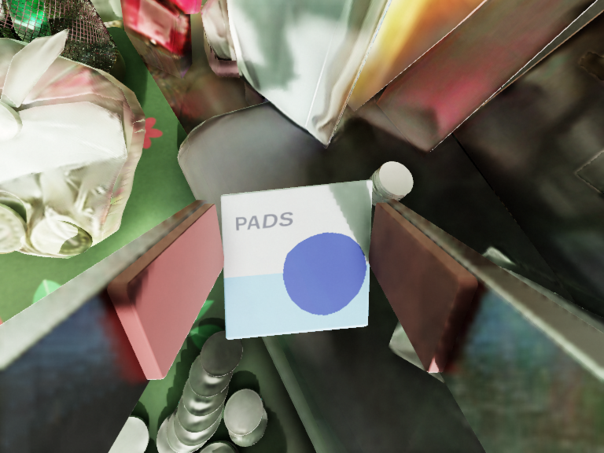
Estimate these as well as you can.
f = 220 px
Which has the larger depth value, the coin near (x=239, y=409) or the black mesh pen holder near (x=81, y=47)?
black mesh pen holder

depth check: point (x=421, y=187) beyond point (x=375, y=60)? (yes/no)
yes

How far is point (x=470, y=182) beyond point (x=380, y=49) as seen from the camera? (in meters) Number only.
0.05

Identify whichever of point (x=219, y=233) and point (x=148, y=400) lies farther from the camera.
point (x=148, y=400)

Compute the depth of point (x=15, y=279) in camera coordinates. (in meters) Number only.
0.13

